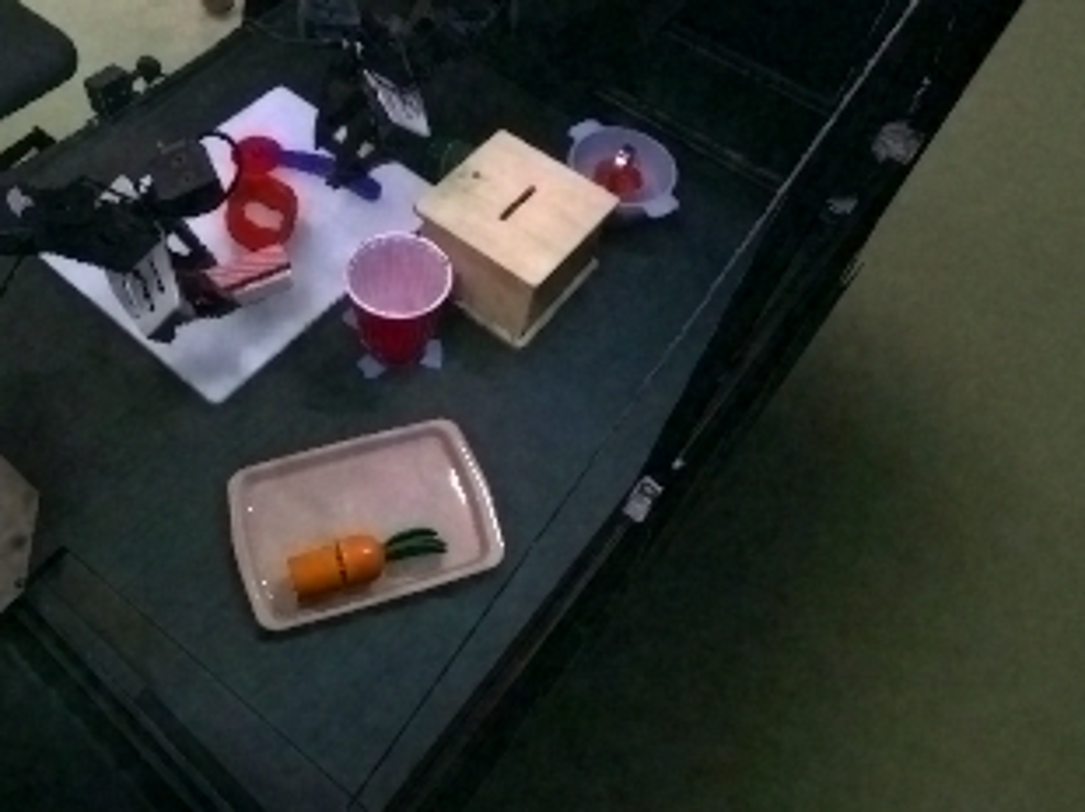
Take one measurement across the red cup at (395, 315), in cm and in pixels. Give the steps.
Physical span ≈ 12.9 cm
Edges: (395, 234), (395, 366)
Span in the image = 366 - 234 = 132 px
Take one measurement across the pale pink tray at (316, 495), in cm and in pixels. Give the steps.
Physical span ≈ 23.2 cm
Edges: (234, 556), (489, 487)
Span in the image = √((489 - 234)² + (556 - 487)²) = 264 px
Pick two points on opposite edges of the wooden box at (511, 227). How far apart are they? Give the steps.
Physical span ≈ 18.5 cm
Edges: (455, 309), (557, 161)
Span in the image = √((557 - 455)² + (309 - 161)²) = 180 px
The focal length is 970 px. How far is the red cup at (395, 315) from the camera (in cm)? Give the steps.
Depth = focal length · physical span / span in the image = 970 · 12.9 / 132 = 94.8 cm
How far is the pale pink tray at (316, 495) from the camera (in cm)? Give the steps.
Depth = focal length · physical span / span in the image = 970 · 23.2 / 264 = 85.2 cm
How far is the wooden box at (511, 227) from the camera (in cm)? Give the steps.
Depth = focal length · physical span / span in the image = 970 · 18.5 / 180 = 99.7 cm
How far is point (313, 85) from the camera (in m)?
1.211
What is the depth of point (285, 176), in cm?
110.5
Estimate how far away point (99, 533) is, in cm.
84.0
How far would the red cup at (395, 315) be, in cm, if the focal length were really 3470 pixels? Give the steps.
Depth = focal length · physical span / span in the image = 3470 · 12.9 / 132 = 339.1 cm
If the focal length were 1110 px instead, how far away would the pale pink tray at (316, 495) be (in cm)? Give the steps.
Depth = focal length · physical span / span in the image = 1110 · 23.2 / 264 = 97.5 cm
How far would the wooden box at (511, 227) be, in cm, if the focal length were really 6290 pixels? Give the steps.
Depth = focal length · physical span / span in the image = 6290 · 18.5 / 180 = 646.5 cm
